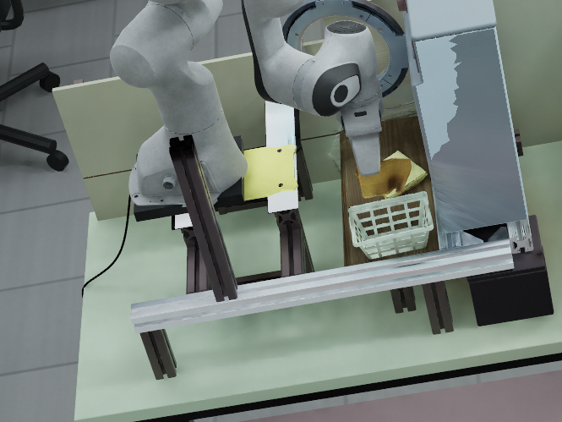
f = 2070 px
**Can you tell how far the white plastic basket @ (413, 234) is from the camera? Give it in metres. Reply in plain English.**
The white plastic basket @ (413, 234) lies at roughly 3.78m from the camera.

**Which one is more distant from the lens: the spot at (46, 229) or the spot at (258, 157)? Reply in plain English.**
Of the spot at (46, 229) and the spot at (258, 157), the more remote from the camera is the spot at (46, 229).

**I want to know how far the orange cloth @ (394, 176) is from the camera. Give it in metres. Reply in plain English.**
The camera is separated from the orange cloth @ (394, 176) by 3.74m.

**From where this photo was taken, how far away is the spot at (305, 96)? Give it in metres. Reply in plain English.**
The estimated depth of the spot at (305, 96) from the camera is 3.53m.

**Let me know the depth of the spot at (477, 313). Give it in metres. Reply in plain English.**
The z-distance from the camera to the spot at (477, 313) is 3.73m.

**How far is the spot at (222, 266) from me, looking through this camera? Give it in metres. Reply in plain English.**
The range from the camera to the spot at (222, 266) is 3.65m.

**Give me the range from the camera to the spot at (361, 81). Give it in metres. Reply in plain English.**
Looking through the camera, the spot at (361, 81) is about 3.57m away.

